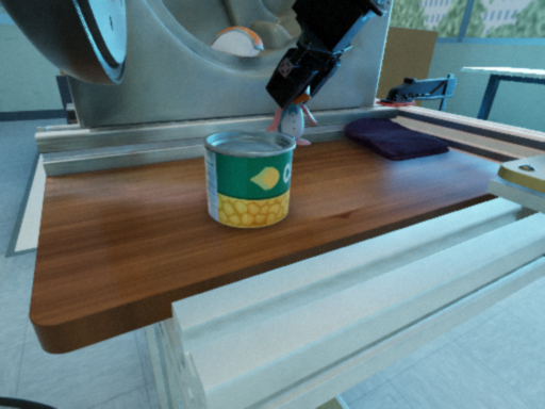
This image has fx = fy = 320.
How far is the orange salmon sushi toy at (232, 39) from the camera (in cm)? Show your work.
Real span: about 5.4 cm
Opposite edges: (216, 36), (262, 46)
Apparent span = sqrt((262 - 216)^2 + (46 - 36)^2) = 47 px
Distance = focal length * real span / apparent span = 320 * 5.4 / 47 = 36.8 cm
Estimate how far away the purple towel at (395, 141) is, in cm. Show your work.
Real span: about 11.4 cm
Opposite edges: (349, 123), (429, 156)
Apparent span = sqrt((429 - 349)^2 + (156 - 123)^2) = 87 px
Distance = focal length * real span / apparent span = 320 * 11.4 / 87 = 41.9 cm
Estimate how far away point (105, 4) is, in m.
0.146
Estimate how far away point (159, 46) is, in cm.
30.3
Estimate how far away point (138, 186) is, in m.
0.286
